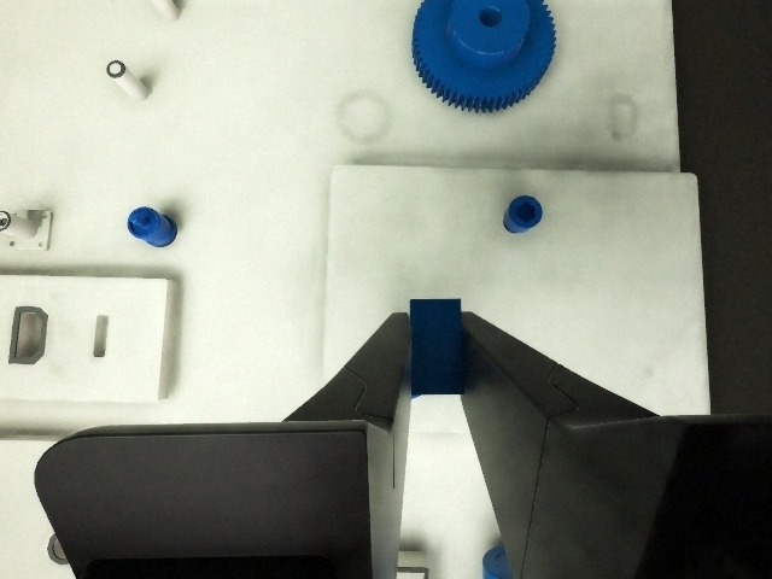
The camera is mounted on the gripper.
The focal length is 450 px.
For the small blue cylinder at (x=515, y=218), the width is 0.012 meters.
In reality, the blue cylindrical connector is 0.013 meters wide.
The actual distance between the blue cylindrical connector at (x=145, y=222) and the small blue cylinder at (x=515, y=218) is close to 0.144 meters.
